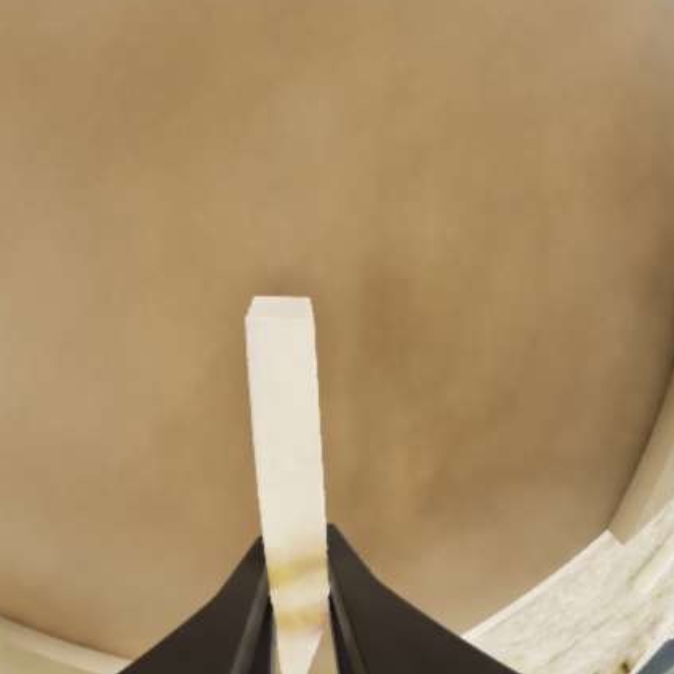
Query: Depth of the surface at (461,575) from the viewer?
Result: Approximately 14.8 centimetres
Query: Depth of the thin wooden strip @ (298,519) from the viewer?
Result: Approximately 8.1 centimetres
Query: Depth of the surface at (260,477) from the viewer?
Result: Approximately 7.7 centimetres
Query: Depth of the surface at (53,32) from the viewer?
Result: Approximately 8.0 centimetres
